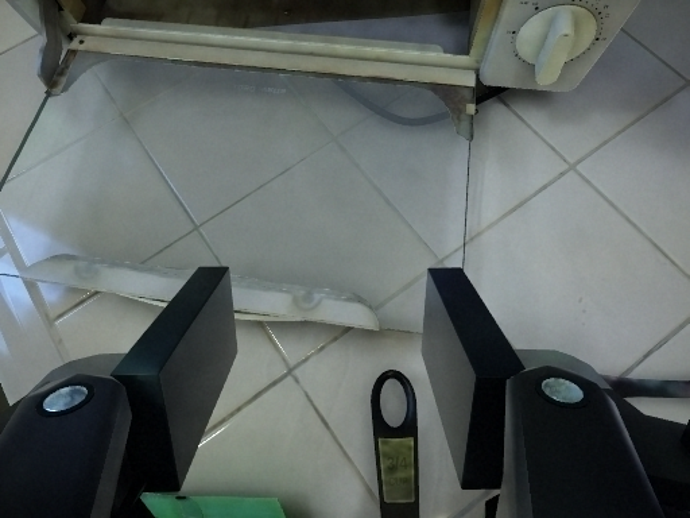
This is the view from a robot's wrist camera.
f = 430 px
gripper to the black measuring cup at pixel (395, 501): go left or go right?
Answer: right
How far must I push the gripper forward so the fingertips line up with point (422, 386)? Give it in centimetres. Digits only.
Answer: 11.3
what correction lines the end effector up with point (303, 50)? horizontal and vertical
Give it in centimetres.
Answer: 2.3 left, 6.9 up
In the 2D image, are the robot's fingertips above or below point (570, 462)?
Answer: above
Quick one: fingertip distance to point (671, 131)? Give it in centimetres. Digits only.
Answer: 30.9
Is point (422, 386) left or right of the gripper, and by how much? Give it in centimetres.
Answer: 4.7 right
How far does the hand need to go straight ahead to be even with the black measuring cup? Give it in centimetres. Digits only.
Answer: 5.2
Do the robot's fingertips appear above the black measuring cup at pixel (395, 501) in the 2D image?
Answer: yes
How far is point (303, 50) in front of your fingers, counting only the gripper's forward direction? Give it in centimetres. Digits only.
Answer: 23.0
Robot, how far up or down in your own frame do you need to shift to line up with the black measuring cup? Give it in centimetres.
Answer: 12.4 down
